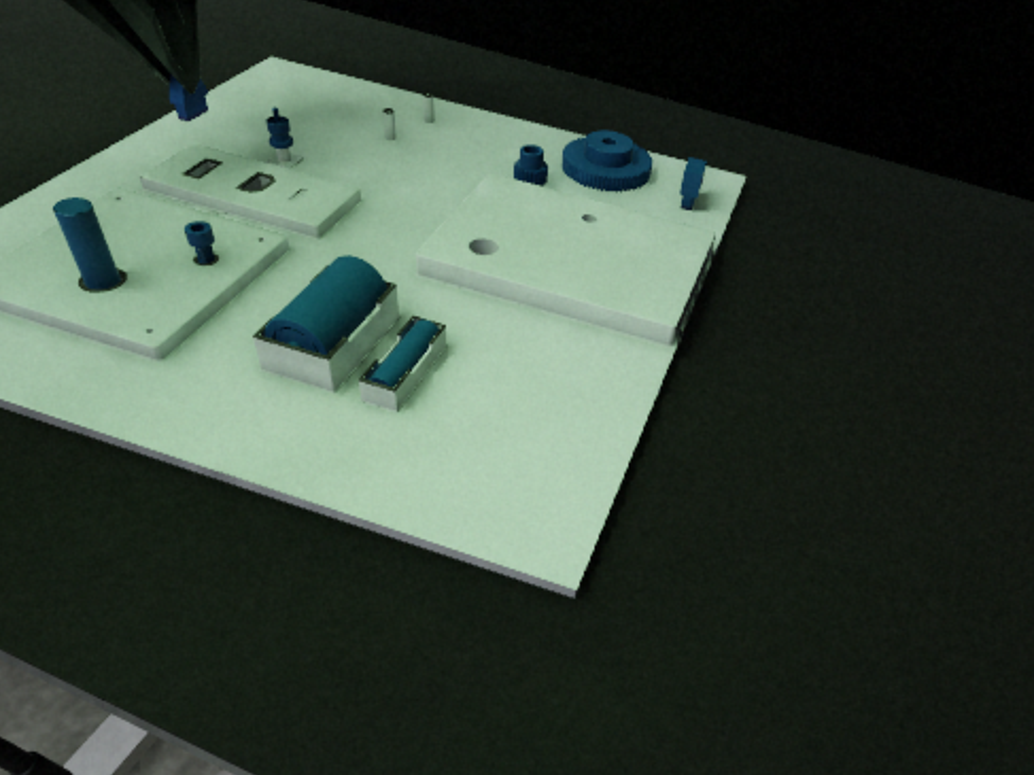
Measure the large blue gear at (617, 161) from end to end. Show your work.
Physical size ≈ 6.1 cm
Edge pixels: (563, 155), (651, 165)
Apparent size = √((651 - 563)² + (165 - 155)²) = 89 px
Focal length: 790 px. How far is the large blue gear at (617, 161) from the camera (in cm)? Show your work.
Depth = focal length × physical size / apparent size = 790 × 6.1 / 89 = 54.1 cm
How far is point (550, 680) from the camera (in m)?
0.291
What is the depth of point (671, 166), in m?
0.567
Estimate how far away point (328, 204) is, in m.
0.466
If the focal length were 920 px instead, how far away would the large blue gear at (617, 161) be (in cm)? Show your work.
Depth = focal length × physical size / apparent size = 920 × 6.1 / 89 = 63.1 cm
